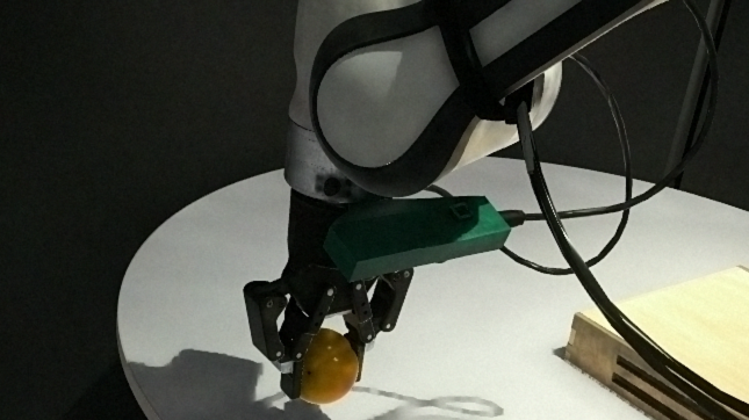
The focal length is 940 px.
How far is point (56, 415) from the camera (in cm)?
163.3
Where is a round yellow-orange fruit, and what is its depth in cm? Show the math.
Location: (337, 355)
Endpoints: (327, 403), (334, 330)
Size in pixels = sqrt((334 - 327)^2 + (403 - 330)^2) = 73 px
Real size ≈ 5.8 cm
Distance from the camera = focal length * real size / size in pixels = 940 * 5.8 / 73 = 74.7 cm
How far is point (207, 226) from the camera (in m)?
1.17
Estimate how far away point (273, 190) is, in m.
1.30
